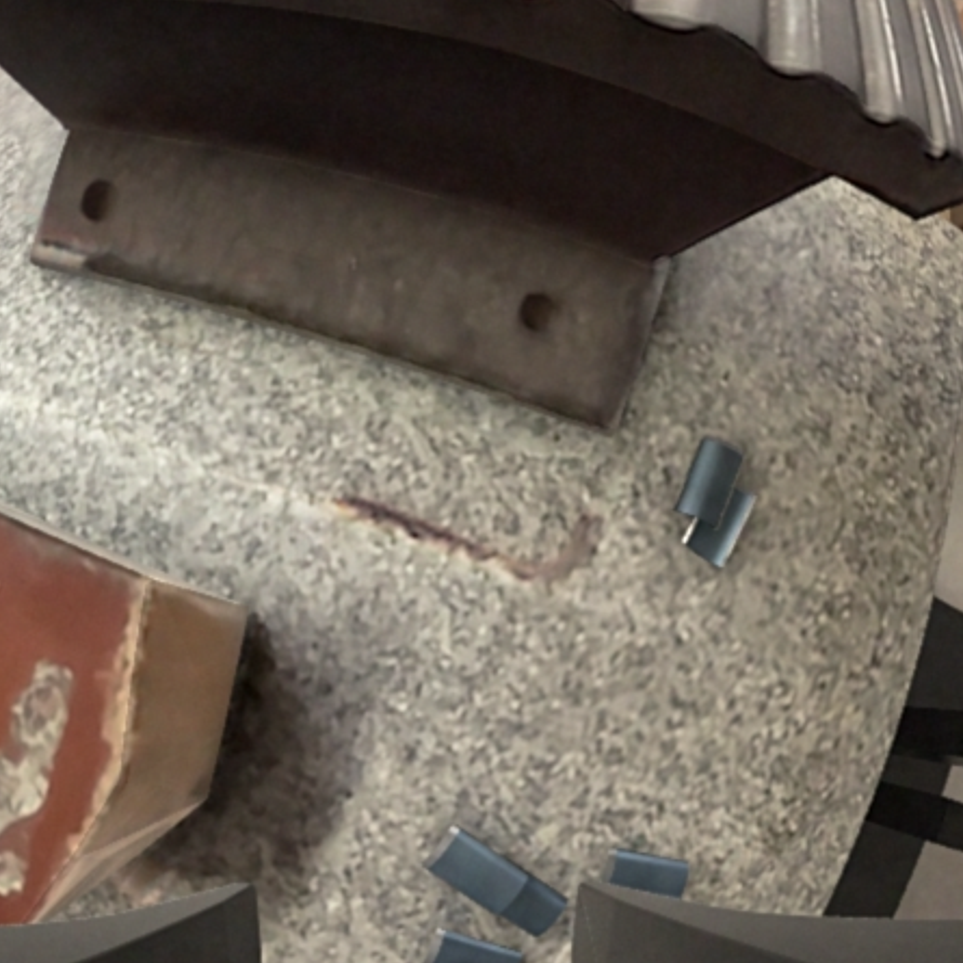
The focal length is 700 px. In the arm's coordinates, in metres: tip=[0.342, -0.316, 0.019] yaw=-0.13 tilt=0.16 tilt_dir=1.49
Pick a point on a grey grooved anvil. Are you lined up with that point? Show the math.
Grey grooved anvil: pixel (453, 133)
Going straight down, the gripper lands at: (414, 798)
Offset right in the picture ≈ 0.009 m
Offset up in the picture ≈ 0.152 m
Picture right, in the arm's axes = (cos(yaw), sin(yaw)) = (cos(-0.13), sin(-0.13)) = (0.992, -0.130)
Picture up, in the arm's axes = (-sin(yaw), cos(yaw)) = (0.130, 0.992)
Move = offset right * picture right + offset up * picture up = 0.009 * (0.992, -0.130) + 0.152 * (0.130, 0.992) = (0.029, 0.150) m
Goal = tip + move = (0.342, -0.316) + (0.029, 0.150) = (0.371, -0.166) m
Length of the move = sqrt(0.029^2 + 0.150^2) = 0.153 m
Lined up (within 0.02 m)? 0.153 >= 0.02, so no
